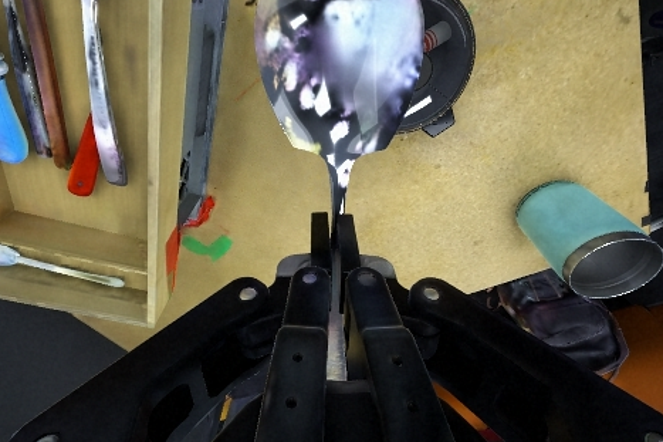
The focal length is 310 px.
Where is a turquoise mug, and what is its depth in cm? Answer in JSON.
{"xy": [628, 256], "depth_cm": 34.8}
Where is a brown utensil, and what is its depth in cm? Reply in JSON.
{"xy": [51, 118], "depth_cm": 23.4}
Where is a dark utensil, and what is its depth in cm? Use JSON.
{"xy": [37, 122], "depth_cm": 23.6}
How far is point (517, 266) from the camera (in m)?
0.474
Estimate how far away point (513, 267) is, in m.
0.476
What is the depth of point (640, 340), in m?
1.177
